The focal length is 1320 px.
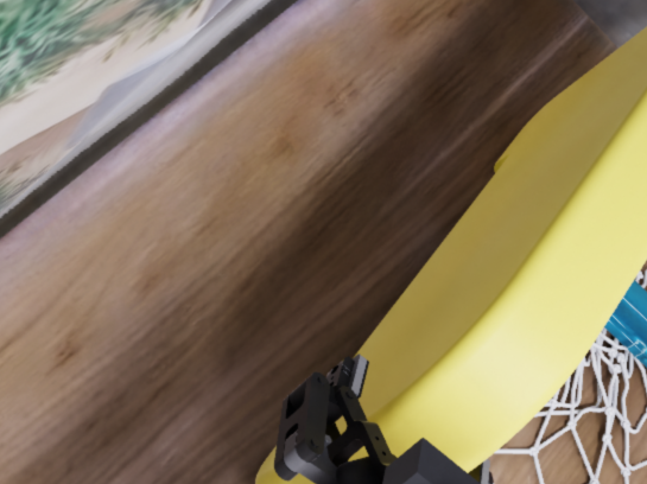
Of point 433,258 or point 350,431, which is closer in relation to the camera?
point 350,431

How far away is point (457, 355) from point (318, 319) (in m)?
0.28

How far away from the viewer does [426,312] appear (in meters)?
0.84

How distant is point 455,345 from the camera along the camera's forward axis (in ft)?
2.33

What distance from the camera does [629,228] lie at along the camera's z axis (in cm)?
76.2

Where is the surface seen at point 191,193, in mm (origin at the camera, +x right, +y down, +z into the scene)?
(-96, -35, 971)

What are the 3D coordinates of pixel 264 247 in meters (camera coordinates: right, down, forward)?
(-0.044, 0.004, 0.980)

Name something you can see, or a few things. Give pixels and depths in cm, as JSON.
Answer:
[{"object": "toy basketball hoop", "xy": [489, 299], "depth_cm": 72.5}]

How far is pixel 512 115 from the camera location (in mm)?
1131

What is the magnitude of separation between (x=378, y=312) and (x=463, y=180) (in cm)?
15.1

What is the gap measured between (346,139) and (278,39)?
97mm

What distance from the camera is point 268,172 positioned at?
3.300 ft

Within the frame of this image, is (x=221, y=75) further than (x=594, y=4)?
No

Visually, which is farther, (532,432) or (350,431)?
(532,432)

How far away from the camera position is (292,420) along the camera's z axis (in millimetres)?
665

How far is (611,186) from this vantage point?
0.77m

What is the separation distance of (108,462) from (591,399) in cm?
40.1

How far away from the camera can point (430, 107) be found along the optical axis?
1096 millimetres
